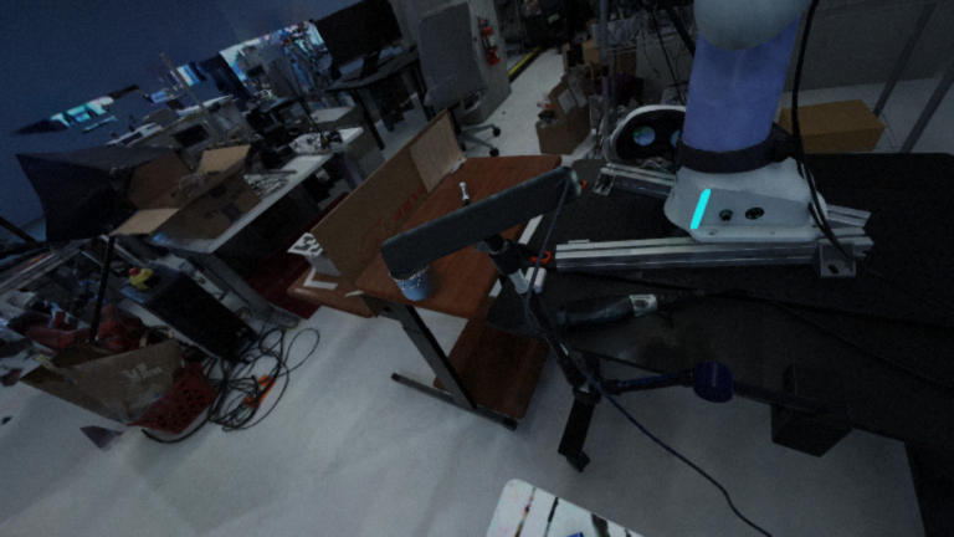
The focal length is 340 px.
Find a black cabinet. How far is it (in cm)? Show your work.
Pixel: (178, 295)
Edge pixels: (174, 329), (202, 288)
Span in pixels = sqrt((202 - 174)^2 + (329 - 288)^2) = 50 px
True span ≈ 26.1 cm
Depth = focal length * true span / span in pixels = 340 * 26.1 / 50 = 177.5 cm
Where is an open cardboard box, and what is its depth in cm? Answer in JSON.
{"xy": [216, 199], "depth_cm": 158.4}
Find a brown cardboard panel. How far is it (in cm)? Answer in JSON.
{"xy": [395, 199], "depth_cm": 93.8}
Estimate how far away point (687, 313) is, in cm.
56.2
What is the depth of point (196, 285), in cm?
171.5
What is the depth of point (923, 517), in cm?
78.3
